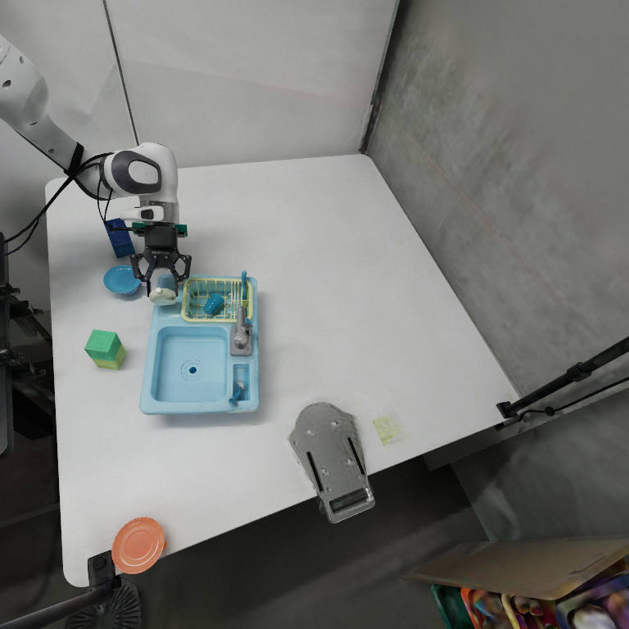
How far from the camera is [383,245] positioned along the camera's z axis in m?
1.396

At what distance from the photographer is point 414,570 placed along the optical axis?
145.4cm

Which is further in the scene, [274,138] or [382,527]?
[382,527]

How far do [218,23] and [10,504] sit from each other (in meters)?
1.616

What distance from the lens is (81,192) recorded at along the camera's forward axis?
127.7 centimetres

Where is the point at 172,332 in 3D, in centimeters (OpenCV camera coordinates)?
(-37.2, 4.8, 100.1)

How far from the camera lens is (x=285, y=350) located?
43.36 inches

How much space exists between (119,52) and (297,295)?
0.837 meters

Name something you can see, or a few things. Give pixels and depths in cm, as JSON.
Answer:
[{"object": "grey toy faucet", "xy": [242, 329], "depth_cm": 79.4}, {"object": "cream toy detergent bottle", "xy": [164, 297], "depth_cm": 91.9}, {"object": "orange round dish", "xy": [128, 546], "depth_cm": 76.4}, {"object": "blue round dish", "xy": [120, 278], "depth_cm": 108.1}, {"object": "grey metal plate", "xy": [341, 467], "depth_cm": 93.7}, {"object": "light green dish rack", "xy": [244, 303], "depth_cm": 106.1}]

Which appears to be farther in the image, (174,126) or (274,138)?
(274,138)

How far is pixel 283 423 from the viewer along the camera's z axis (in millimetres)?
990

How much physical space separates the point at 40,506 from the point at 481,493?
1642 mm

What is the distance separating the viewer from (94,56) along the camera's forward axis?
3.431 feet

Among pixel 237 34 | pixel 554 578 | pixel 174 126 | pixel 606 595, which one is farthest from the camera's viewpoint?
pixel 174 126

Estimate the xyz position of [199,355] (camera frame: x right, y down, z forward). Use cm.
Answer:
(-30.3, 10.7, 100.8)

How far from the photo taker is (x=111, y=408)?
3.074 feet

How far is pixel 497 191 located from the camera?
108.1cm

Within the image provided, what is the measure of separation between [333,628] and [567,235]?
58.95 inches
